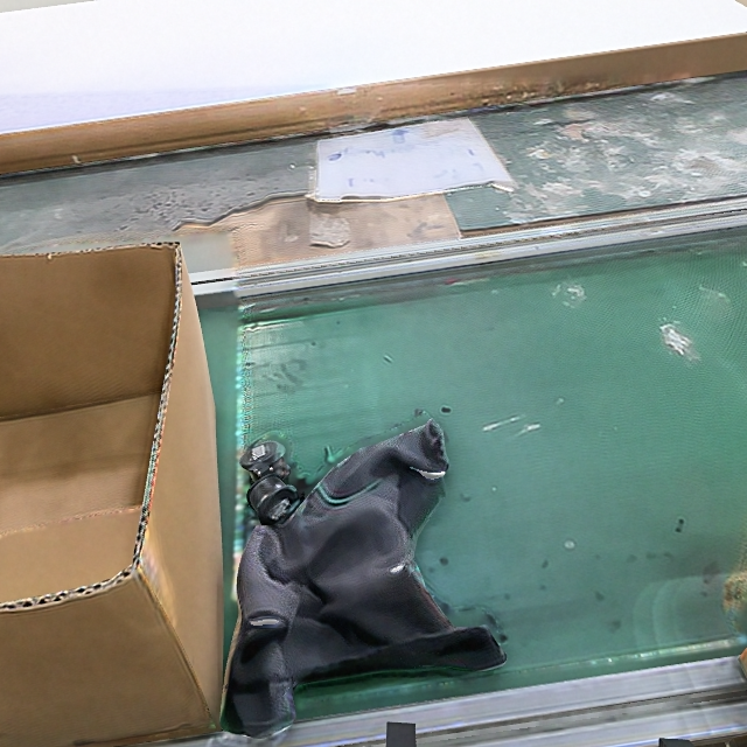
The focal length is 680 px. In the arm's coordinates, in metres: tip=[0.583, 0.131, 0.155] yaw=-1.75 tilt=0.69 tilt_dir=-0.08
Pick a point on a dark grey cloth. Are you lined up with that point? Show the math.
Dark grey cloth: at (316, 622)
Spot straight below the gripper: below the image
Error right in the image ≈ -0.107 m
Error up in the image ≈ 0.140 m
Image right, in the arm's axes = (cos(yaw), sin(yaw)) = (cos(-1.75), sin(-1.75)) = (-0.178, -0.984)
Image up, in the arm's axes = (-sin(yaw), cos(yaw)) = (0.984, -0.178)
Move = error right × image right + error up × image up = -0.107 × (-0.178, -0.984) + 0.140 × (0.984, -0.178) = (0.157, 0.080) m
Goal = tip + move = (0.583, 0.131) + (0.157, 0.080) = (0.740, 0.211) m
Length of the move = √(0.157² + 0.080²) = 0.176 m
Lined up (within 0.02 m)? 0.176 ≥ 0.02, so no
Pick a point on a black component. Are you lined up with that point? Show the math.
Black component: at (255, 461)
Spot straight below the gripper: below the image
Error right in the image ≈ -0.170 m
Error up in the image ≈ 0.265 m
Image right, in the arm's axes = (cos(yaw), sin(yaw)) = (cos(-1.75), sin(-1.75)) = (-0.178, -0.984)
Image up, in the arm's axes = (-sin(yaw), cos(yaw)) = (0.984, -0.178)
Move = error right × image right + error up × image up = -0.170 × (-0.178, -0.984) + 0.265 × (0.984, -0.178) = (0.291, 0.120) m
Goal = tip + move = (0.583, 0.131) + (0.291, 0.120) = (0.874, 0.251) m
Length of the move = √(0.291² + 0.120²) = 0.315 m
Lined up (within 0.02 m)? 0.315 ≥ 0.02, so no
